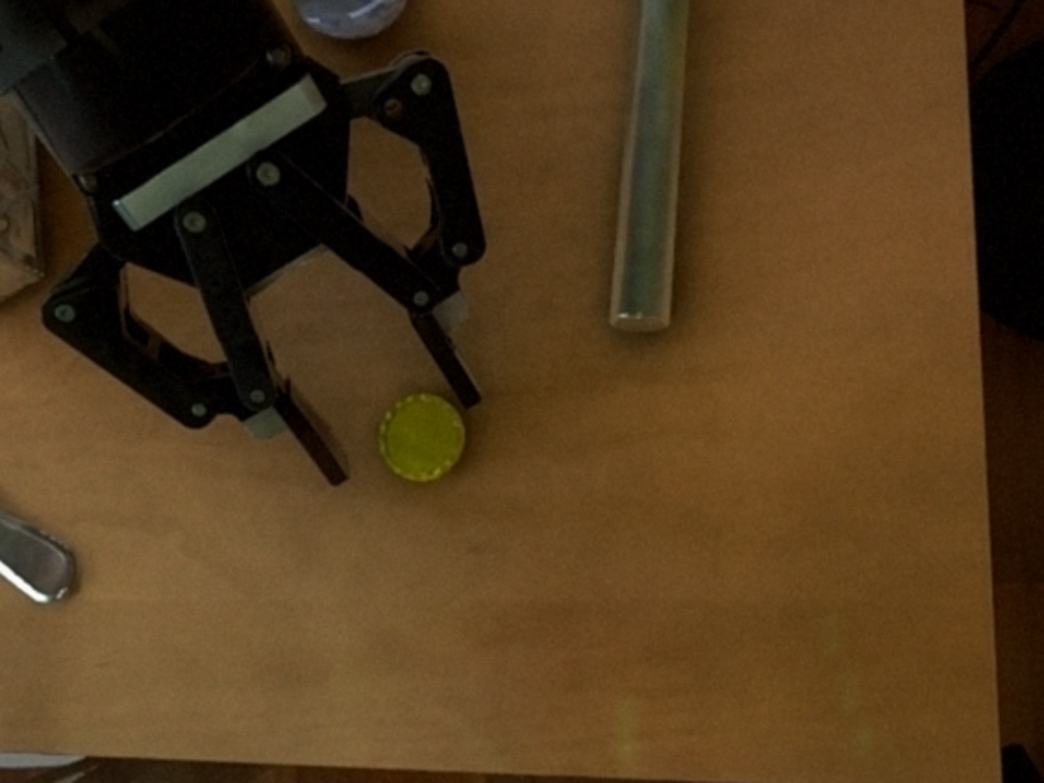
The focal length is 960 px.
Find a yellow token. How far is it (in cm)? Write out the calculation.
Pixel: (434, 441)
Endpoints: (422, 394), (422, 481)
Size in the image = 481 - 394 = 87 px
True size ≈ 3.3 cm
Depth = focal length · true size / size in the image = 960 · 3.3 / 87 = 36.4 cm
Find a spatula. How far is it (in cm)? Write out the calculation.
Pixel: (639, 306)
Endpoints: (626, 130), (680, 134)
Size in the image = √((680 - 626)² + (134 - 130)²) = 54 px
True size ≈ 1.9 cm
Depth = focal length · true size / size in the image = 960 · 1.9 / 54 = 33.8 cm
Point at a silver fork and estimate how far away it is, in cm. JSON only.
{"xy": [49, 567], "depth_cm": 38.4}
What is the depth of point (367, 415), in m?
0.365
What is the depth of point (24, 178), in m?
0.397
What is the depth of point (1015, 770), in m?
0.900
